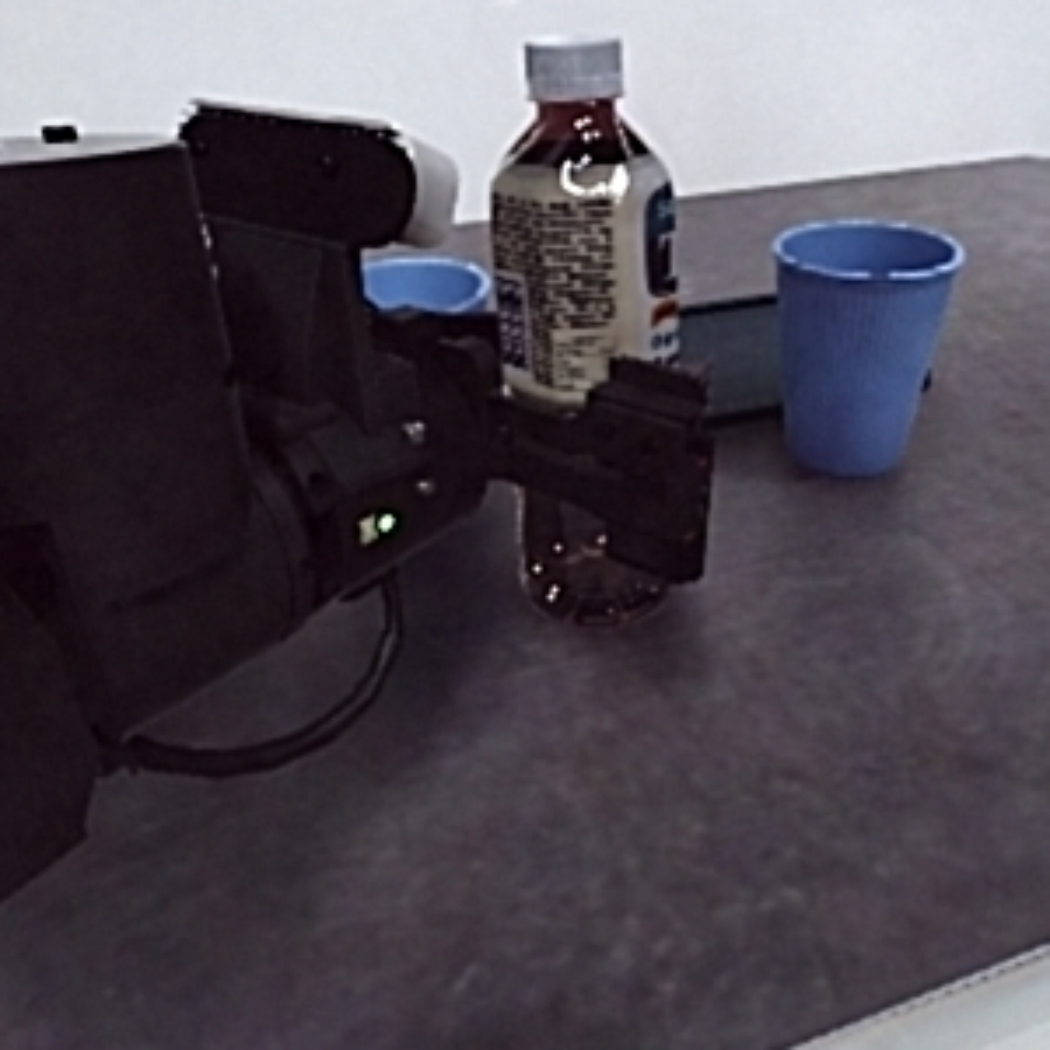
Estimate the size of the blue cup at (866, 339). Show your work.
Physical span: about 12.7 cm
Endpoints: (866, 221), (866, 479)
Span in pixels = 479 - 221 = 258 px
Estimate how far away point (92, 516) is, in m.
0.15
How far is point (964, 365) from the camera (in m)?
0.54
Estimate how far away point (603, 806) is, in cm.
27.2
